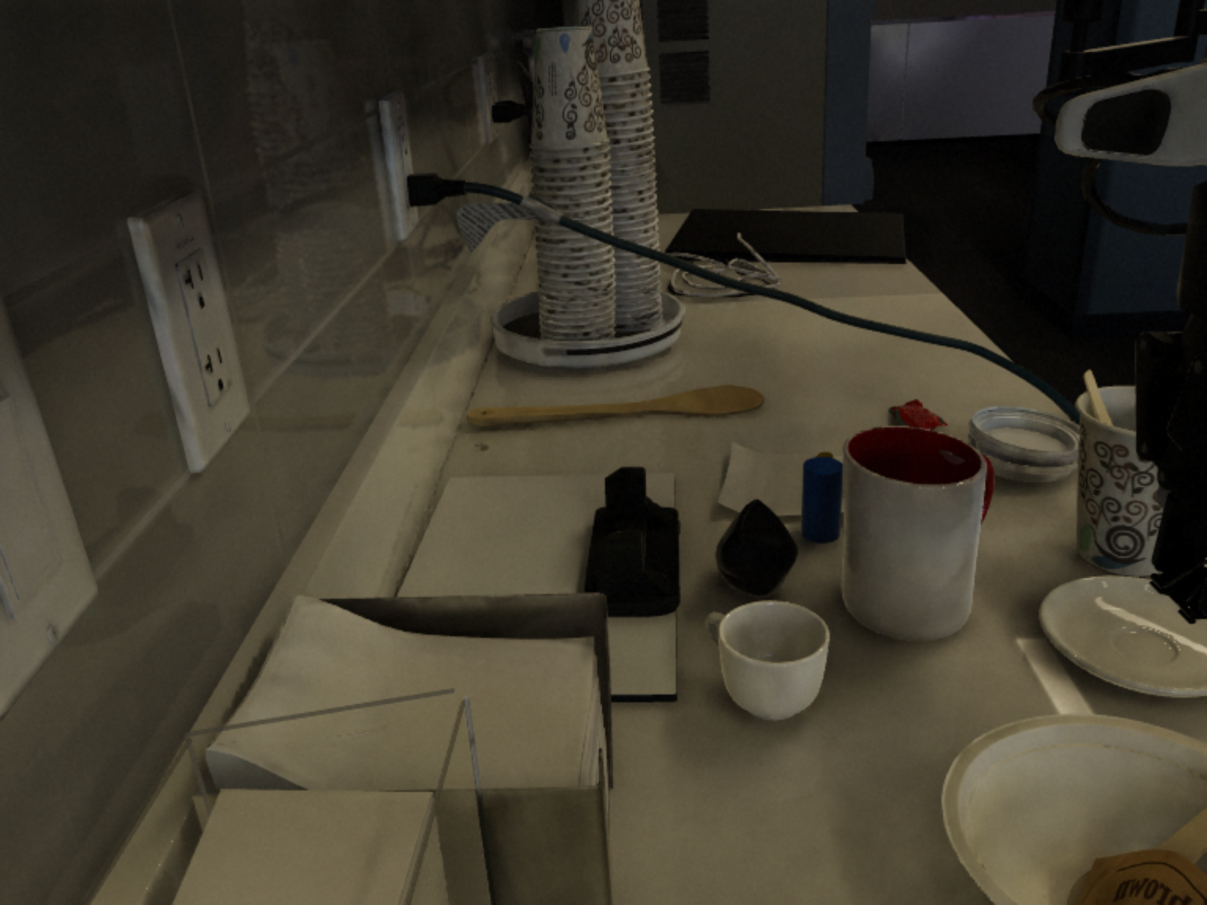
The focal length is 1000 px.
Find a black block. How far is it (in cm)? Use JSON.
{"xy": [640, 567], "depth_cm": 67.0}
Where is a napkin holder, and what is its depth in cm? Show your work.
Location: (535, 835)
Edges: (488, 842), (609, 826)
Apparent size = √((609 - 488)² + (842 - 826)²) = 122 px
Real size ≈ 4.8 cm
Distance from the camera = focal length × real size / apparent size = 1000 × 4.8 / 122 = 39.3 cm
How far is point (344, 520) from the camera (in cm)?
61.7
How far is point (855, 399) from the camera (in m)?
1.01
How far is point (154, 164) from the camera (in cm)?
42.6
